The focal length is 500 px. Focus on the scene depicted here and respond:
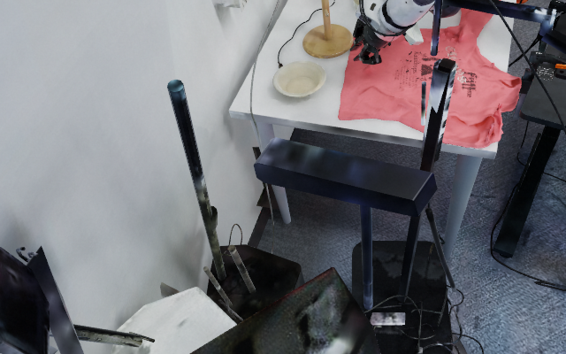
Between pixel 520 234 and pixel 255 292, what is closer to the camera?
pixel 255 292

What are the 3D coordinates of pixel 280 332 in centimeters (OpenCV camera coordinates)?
(-0.4, 27.7, 88.7)

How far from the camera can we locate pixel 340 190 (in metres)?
0.618

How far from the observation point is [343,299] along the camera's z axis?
905 mm

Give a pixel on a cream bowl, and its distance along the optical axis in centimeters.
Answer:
[299,81], 153.2 centimeters

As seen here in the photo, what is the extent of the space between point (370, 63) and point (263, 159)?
0.812m

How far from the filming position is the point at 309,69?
1527 millimetres

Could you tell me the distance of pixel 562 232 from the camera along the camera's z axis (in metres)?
1.898

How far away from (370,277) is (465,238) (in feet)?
4.219

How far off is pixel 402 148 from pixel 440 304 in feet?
3.253

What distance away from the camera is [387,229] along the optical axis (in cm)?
201.4

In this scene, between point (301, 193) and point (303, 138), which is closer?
point (301, 193)

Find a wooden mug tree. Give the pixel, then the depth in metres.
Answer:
(322, 39), 1.620 metres

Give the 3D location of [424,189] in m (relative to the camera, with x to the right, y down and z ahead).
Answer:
(0.170, 0.015, 0.594)

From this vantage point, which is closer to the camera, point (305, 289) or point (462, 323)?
point (305, 289)

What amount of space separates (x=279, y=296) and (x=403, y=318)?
1.175ft

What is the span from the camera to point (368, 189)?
0.595 m

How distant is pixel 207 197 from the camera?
1.044m

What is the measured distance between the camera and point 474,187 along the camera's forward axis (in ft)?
6.805
